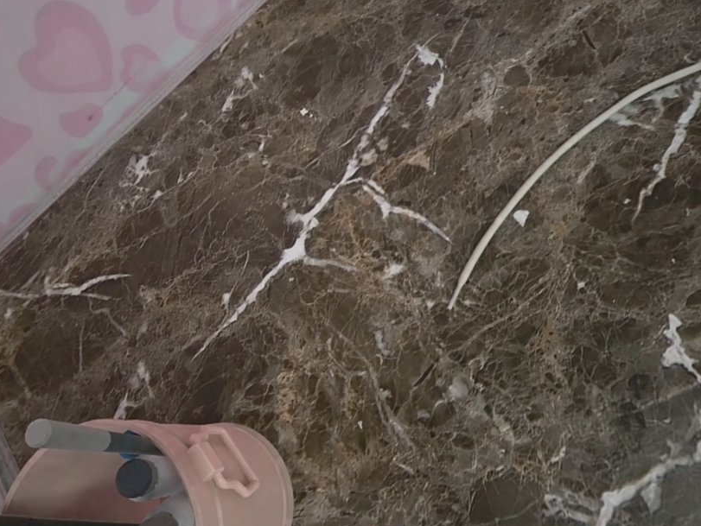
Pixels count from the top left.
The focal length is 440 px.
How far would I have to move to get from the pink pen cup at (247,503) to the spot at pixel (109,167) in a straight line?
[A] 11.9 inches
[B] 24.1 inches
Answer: A
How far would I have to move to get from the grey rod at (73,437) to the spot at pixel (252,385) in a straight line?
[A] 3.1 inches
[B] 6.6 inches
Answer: B
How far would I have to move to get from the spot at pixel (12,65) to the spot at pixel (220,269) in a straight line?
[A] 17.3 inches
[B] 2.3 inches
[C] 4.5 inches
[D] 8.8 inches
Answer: D
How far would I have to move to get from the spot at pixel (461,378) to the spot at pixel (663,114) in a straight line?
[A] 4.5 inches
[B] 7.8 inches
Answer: B
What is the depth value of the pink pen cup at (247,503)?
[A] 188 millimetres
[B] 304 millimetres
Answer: A
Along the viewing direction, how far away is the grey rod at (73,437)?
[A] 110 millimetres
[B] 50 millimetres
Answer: A
